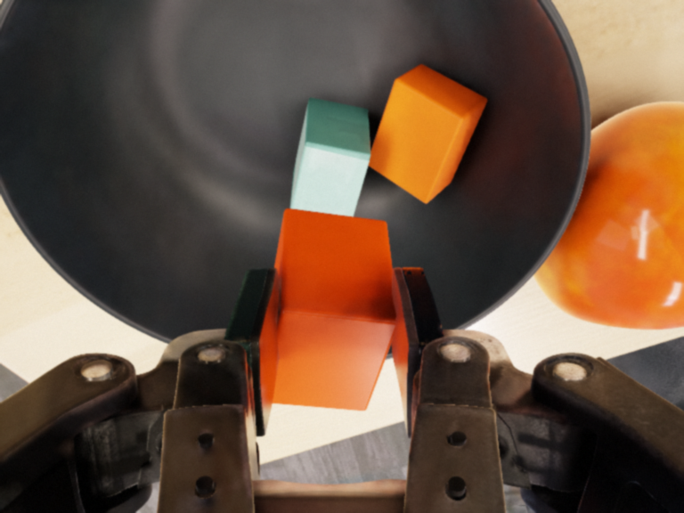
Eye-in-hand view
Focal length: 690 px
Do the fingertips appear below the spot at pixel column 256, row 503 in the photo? nope
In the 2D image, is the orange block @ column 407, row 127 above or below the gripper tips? above
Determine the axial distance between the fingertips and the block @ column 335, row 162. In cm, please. 7.5
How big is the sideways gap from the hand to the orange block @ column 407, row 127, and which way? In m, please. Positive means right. +0.024
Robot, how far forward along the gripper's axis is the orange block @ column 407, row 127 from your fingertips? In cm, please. 8.4
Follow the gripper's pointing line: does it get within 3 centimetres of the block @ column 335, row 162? yep
